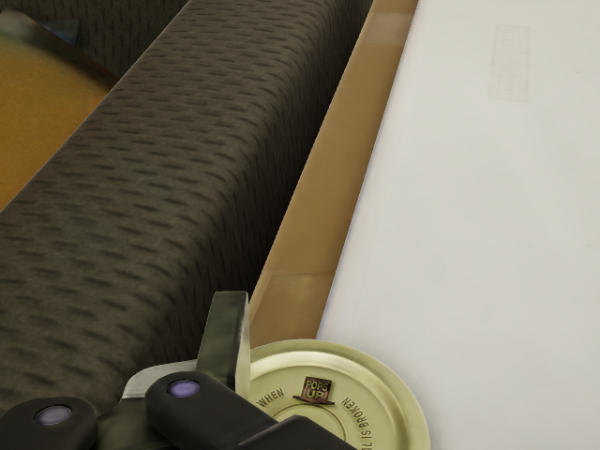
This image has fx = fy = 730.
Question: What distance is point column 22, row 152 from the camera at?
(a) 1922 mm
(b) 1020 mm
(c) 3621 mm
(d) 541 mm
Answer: d

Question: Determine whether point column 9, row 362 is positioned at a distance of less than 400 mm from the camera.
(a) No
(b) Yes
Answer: b

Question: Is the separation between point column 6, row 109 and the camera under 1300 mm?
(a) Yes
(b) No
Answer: a

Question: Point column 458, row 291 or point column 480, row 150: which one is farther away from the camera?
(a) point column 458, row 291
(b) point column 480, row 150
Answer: b

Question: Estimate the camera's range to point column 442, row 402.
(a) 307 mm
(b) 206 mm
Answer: b

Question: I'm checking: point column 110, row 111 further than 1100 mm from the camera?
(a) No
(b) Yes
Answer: a

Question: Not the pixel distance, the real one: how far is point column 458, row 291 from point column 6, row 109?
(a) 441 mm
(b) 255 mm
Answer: a

